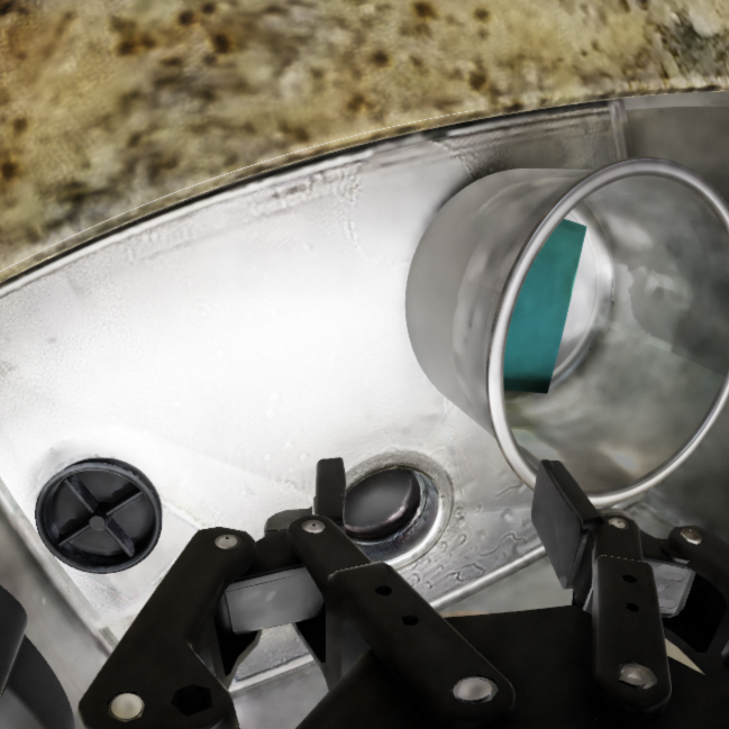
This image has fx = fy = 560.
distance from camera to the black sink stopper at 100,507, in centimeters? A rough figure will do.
Approximately 33cm.
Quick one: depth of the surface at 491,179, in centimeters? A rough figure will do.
Approximately 33cm.
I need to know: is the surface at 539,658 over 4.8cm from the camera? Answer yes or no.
Yes.
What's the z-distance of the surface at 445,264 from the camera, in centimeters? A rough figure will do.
Approximately 30cm.
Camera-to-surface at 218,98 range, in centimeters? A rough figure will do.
Approximately 16cm.
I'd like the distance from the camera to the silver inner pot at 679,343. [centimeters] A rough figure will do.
Approximately 35cm.
